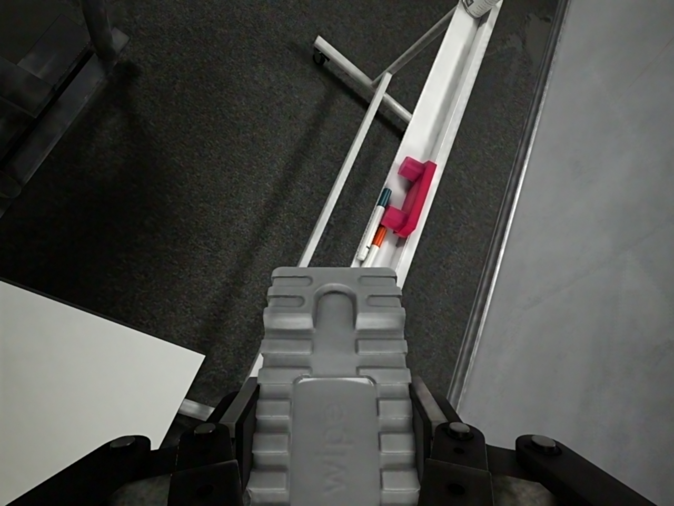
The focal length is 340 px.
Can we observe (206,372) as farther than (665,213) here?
Yes

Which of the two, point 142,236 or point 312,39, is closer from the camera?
point 142,236

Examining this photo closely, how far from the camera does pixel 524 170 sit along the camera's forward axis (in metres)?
0.440

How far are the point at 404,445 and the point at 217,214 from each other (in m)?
1.098

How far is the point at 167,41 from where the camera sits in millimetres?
1079

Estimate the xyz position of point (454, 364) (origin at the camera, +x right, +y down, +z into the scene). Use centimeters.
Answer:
(13.0, 12.3, 37.8)

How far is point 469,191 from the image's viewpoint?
1708mm

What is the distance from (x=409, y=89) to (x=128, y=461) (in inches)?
67.83

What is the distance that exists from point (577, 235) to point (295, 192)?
3.315 ft

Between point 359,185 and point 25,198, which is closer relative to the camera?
point 25,198

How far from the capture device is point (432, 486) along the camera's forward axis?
0.210 ft

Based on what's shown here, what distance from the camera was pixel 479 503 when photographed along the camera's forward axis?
0.196ft

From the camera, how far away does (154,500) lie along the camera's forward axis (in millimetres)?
81

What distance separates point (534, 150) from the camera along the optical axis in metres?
0.446

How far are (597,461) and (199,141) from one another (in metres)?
1.176

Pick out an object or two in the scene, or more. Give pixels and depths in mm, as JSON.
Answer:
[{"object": "white marker", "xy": [370, 230], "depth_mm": 575}, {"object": "pink block", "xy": [415, 202], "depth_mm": 574}]

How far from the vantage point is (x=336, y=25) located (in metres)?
1.396

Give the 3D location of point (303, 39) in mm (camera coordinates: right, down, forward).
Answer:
(-130, -818, 1315)
